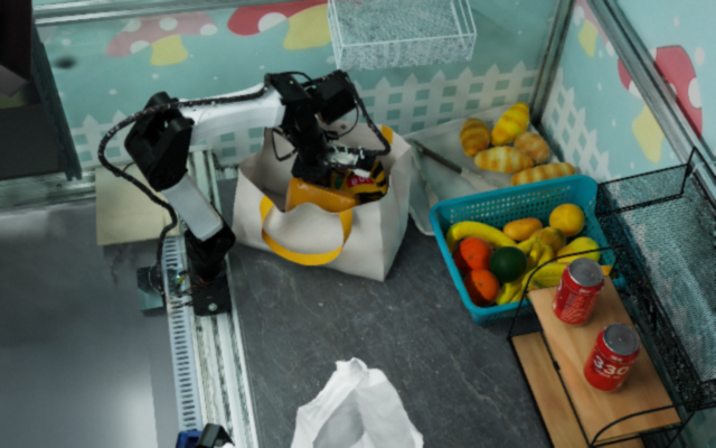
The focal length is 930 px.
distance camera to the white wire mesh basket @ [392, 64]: 168 centimeters
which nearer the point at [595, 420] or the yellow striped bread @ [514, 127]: the point at [595, 420]
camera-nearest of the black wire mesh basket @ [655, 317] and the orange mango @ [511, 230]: the black wire mesh basket
